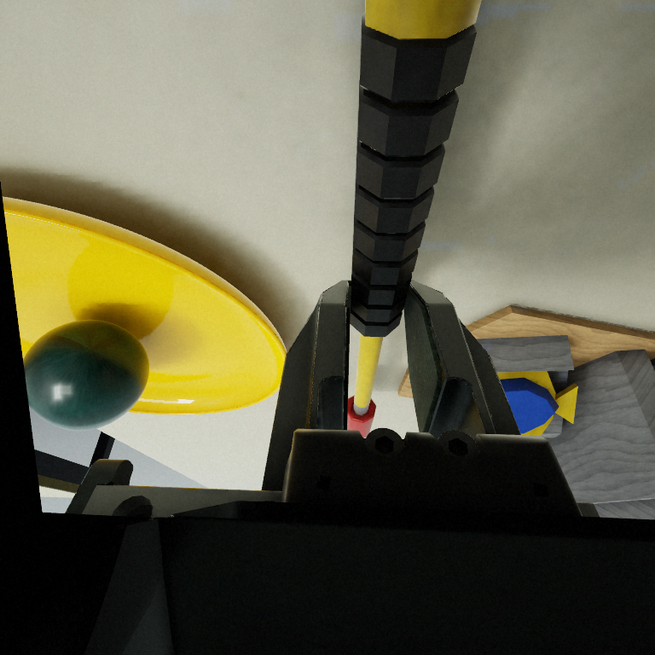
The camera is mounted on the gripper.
Okay, pixel 302,345 versus pixel 560,262: which one's closer to the camera? -> The closer one is pixel 302,345.
Okay, the dark green avocado at pixel 91,381 versus pixel 240,481: which one's closer to the camera? -> The closer one is the dark green avocado at pixel 91,381.
Okay, pixel 51,466 versus pixel 401,220: which one's closer to the camera? -> The closer one is pixel 401,220.
Okay, pixel 272,472 versus pixel 304,147: which one's closer to the camera? -> The closer one is pixel 272,472.
Say how far the dark green avocado at pixel 91,381 is from pixel 560,262. No need to be exact. -> Estimated: 21 centimetres.
Estimate the distance that separates pixel 401,220 and pixel 272,472. No need to be exact. -> About 6 centimetres.
